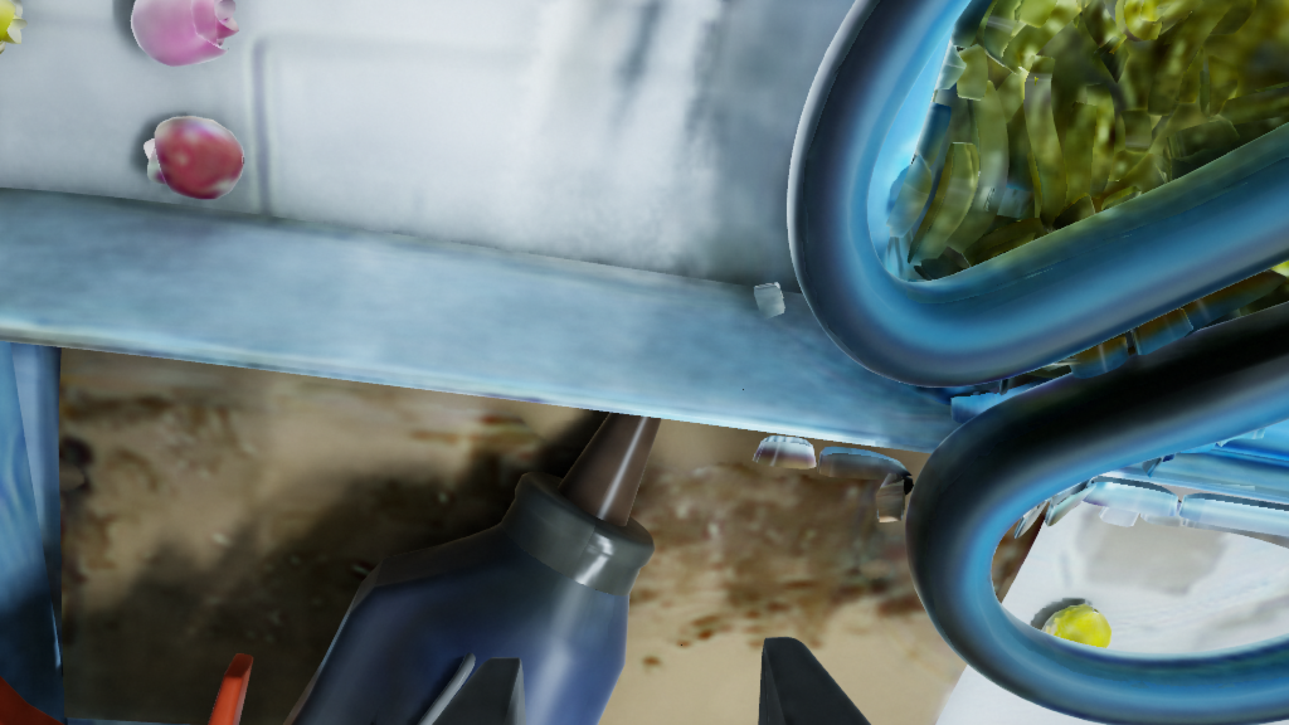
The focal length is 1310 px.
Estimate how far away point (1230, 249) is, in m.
0.113
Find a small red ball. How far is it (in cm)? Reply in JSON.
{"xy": [217, 164], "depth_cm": 14.5}
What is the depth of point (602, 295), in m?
0.149
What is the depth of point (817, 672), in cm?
10.0
